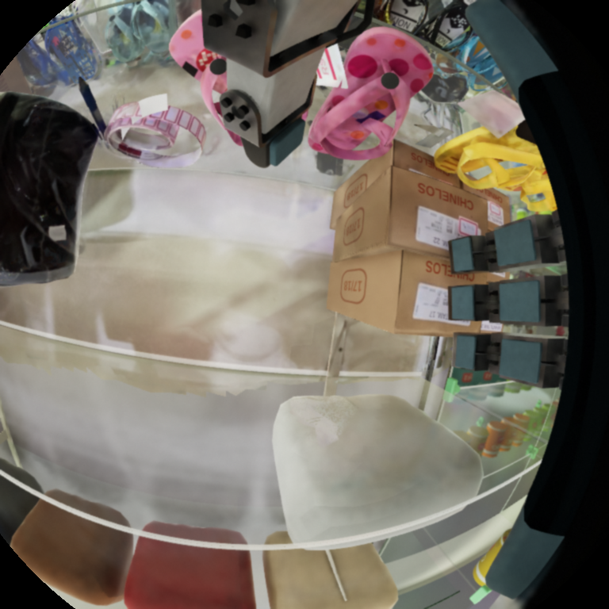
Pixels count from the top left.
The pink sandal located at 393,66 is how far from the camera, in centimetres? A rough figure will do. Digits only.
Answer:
11
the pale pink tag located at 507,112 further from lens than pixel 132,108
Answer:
No
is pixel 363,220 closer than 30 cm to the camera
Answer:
Yes
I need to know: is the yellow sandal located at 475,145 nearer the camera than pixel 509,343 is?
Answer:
No
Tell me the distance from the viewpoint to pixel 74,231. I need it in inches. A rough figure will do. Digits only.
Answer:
8
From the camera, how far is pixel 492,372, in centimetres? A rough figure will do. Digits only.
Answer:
14
